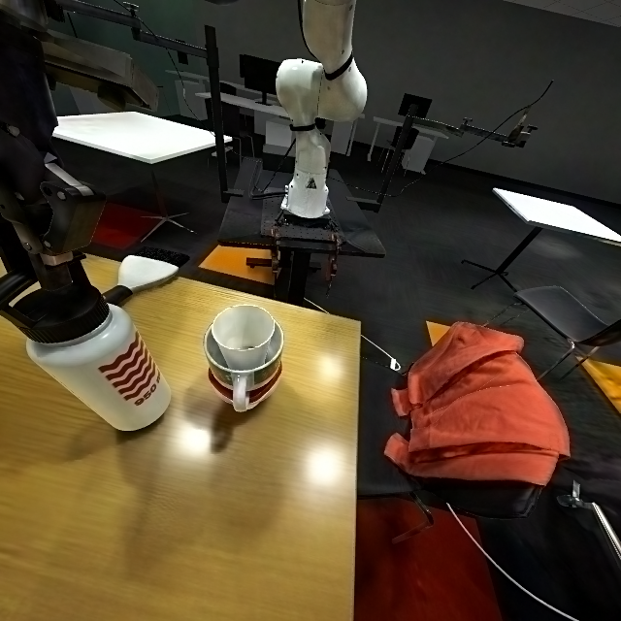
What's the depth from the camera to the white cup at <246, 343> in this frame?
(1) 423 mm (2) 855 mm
(1)
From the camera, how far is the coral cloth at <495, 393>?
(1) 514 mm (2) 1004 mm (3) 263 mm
(1)
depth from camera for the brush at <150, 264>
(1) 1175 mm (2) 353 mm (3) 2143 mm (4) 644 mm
(4)
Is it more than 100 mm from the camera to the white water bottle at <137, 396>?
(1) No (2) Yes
(2)
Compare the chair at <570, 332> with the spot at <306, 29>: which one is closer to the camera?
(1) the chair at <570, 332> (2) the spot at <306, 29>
(2)
